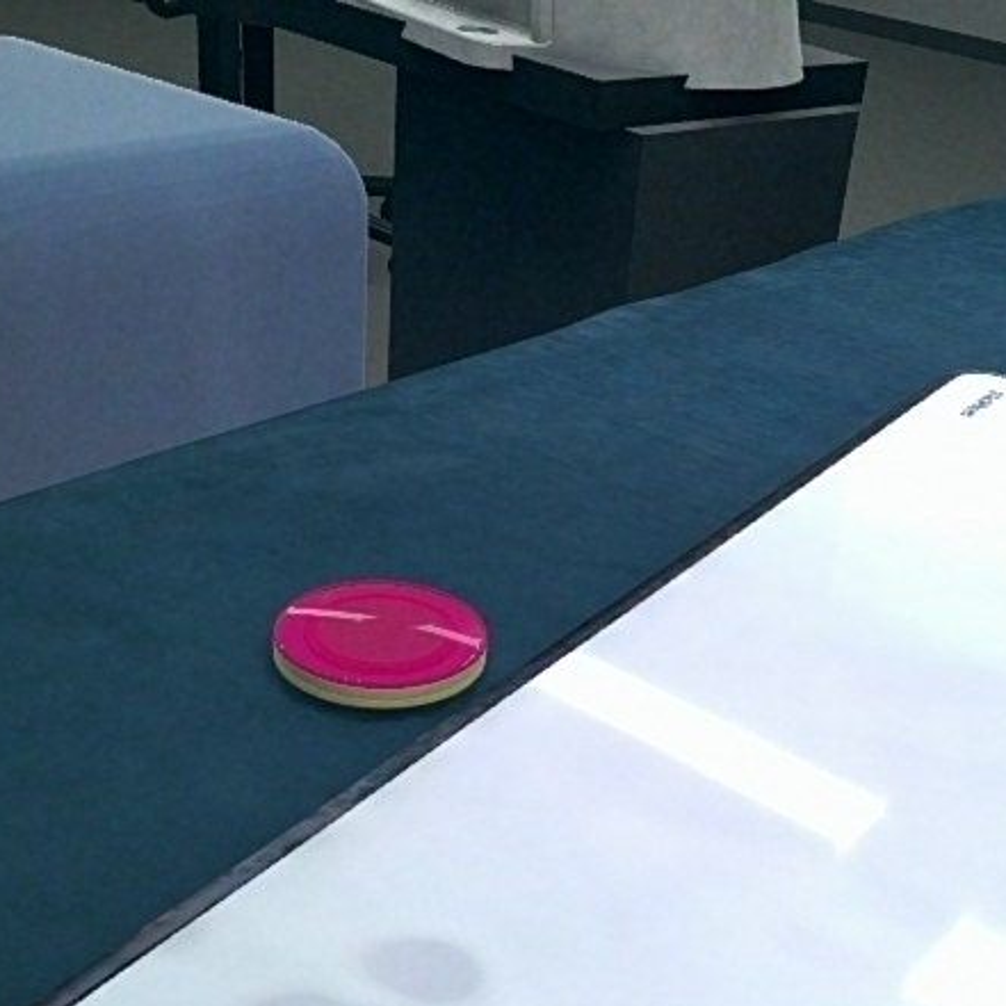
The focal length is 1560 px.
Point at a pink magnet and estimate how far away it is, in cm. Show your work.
Pixel: (325, 637)
Edge pixels: (274, 645), (485, 645)
Size in pixels = 485 − 274 = 211 px
True size ≈ 3.0 cm
Distance from the camera = focal length × true size / size in pixels = 1560 × 3.0 / 211 = 22.2 cm
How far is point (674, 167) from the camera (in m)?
0.600
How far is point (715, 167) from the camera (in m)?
0.619
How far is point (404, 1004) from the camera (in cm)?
16.5
